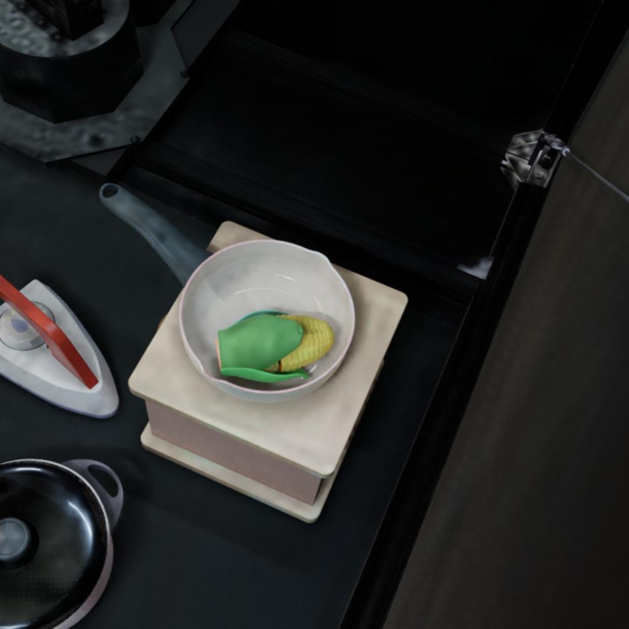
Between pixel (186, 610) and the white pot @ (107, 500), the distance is 98 mm.
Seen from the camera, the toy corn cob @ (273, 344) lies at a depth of 535 mm.
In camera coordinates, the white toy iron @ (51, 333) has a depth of 616 mm.
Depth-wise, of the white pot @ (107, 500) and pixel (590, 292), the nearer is pixel (590, 292).
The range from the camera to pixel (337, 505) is 651 mm.
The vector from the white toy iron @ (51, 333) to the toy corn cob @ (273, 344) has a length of 182 mm.
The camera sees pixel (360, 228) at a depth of 752 mm.
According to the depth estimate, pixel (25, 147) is 739 mm from the camera.
